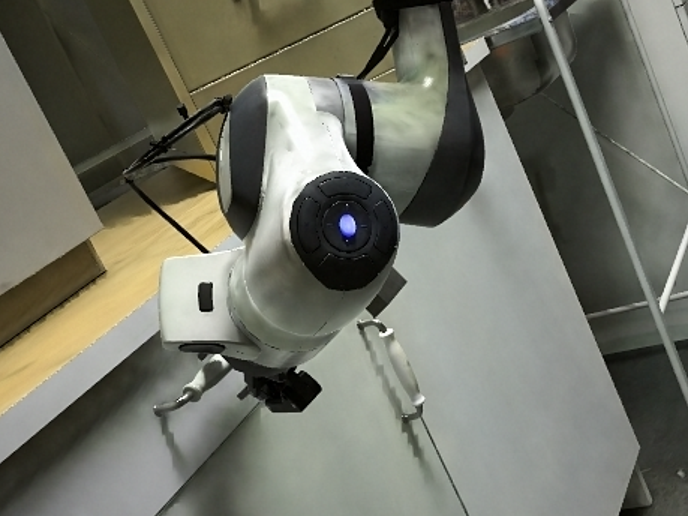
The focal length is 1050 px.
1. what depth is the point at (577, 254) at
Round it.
249 centimetres
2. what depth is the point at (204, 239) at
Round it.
107 centimetres
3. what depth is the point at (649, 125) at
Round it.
228 centimetres
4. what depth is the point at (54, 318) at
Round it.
103 centimetres
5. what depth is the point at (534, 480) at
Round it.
149 centimetres
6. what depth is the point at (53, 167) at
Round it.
109 centimetres
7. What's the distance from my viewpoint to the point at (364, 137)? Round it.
69 centimetres
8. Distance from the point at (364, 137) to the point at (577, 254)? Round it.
189 centimetres
